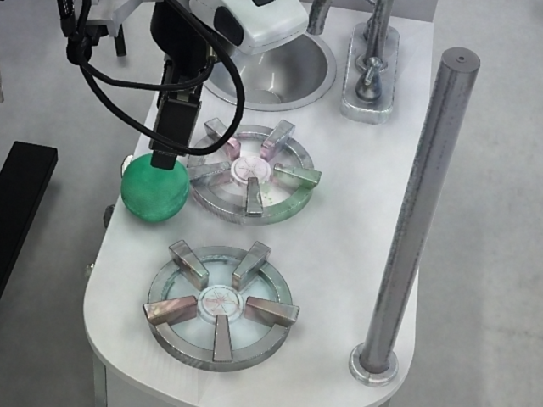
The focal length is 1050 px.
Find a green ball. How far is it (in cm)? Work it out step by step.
Pixel: (160, 186)
Edge pixels: (122, 178), (187, 198)
Span in pixels = √((187 − 122)² + (198 − 178)²) = 68 px
True span ≈ 6.5 cm
Depth = focal length × true span / span in pixels = 1050 × 6.5 / 68 = 100.4 cm
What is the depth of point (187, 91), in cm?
85.8
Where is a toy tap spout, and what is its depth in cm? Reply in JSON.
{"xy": [376, 36], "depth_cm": 114.2}
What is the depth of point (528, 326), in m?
1.496
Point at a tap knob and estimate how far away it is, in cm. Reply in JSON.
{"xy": [371, 88], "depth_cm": 112.5}
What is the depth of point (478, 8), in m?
2.022
